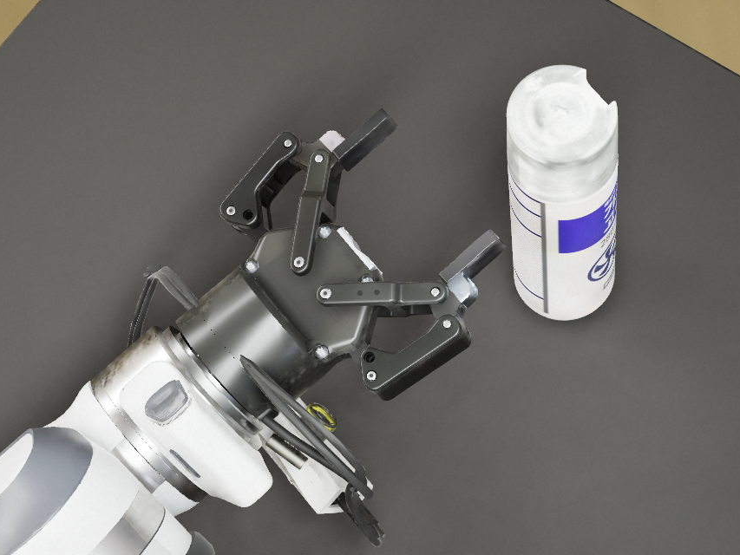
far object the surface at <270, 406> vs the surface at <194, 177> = surface at <194, 177>
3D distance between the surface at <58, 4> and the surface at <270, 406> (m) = 0.41
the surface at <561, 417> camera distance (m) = 1.51
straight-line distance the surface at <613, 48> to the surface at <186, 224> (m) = 0.29
